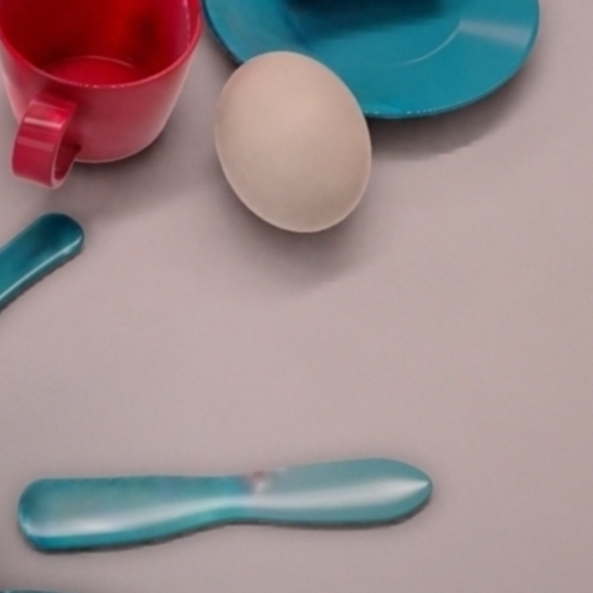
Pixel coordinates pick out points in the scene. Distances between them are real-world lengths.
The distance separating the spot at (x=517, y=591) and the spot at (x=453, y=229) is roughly 4.5 inches.
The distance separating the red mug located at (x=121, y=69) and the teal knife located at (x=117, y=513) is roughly 5.9 inches.
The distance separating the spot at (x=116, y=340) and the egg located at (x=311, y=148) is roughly 2.9 inches.
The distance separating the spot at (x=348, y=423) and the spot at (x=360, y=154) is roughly 2.9 inches.
